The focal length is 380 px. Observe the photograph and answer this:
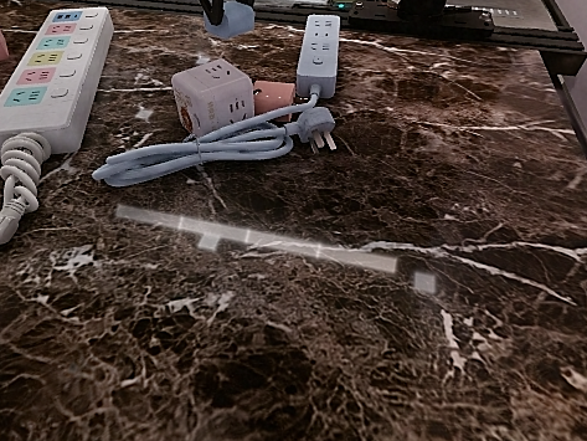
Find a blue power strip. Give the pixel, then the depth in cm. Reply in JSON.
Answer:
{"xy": [322, 121], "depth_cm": 35.0}

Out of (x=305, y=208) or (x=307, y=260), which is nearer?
(x=307, y=260)

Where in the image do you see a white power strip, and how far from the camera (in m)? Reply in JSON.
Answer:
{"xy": [45, 83], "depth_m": 0.385}

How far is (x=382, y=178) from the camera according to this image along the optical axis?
344 millimetres

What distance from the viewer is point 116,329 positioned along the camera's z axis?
23.8 centimetres

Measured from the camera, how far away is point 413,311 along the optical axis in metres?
0.25

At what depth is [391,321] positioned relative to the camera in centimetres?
24.9

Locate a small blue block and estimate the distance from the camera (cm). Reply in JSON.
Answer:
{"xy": [243, 20], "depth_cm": 44.2}

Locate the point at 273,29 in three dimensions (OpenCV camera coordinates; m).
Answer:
(-0.030, -0.281, 0.563)

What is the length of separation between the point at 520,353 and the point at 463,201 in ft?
0.43

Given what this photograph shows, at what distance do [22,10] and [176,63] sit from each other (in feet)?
1.10

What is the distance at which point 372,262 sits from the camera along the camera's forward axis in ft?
0.92

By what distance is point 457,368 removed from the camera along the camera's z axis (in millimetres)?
229

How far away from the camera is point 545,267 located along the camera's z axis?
0.28 meters

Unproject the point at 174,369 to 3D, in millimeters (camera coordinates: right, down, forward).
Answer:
(-72, 90, 222)

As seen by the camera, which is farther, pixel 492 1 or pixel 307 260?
pixel 492 1

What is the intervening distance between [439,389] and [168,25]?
58.9 cm

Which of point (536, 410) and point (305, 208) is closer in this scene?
point (536, 410)

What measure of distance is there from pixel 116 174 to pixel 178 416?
194mm

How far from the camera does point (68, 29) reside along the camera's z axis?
479mm
